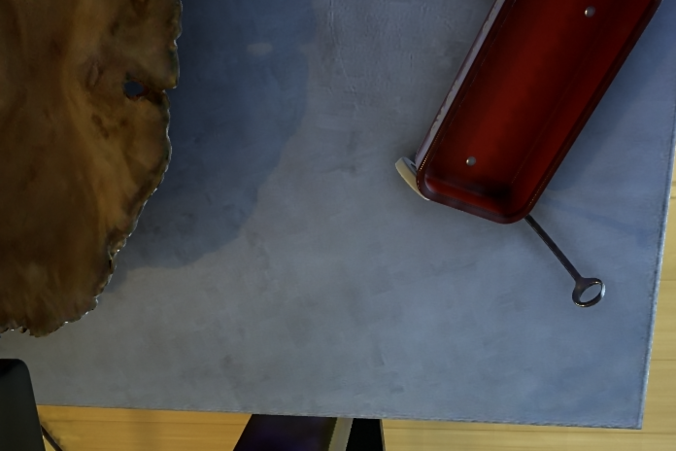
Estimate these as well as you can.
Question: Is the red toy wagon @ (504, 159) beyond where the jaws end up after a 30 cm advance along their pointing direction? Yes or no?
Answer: no

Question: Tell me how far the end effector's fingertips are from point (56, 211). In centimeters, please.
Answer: Something like 23 cm.

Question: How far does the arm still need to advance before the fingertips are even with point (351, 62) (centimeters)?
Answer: 21 cm forward.

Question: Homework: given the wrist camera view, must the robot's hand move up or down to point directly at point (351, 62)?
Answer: Up from the camera's view.

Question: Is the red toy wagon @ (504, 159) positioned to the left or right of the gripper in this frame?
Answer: I'm going with right.

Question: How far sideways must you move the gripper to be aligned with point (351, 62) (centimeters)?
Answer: 1 cm left, roughly.

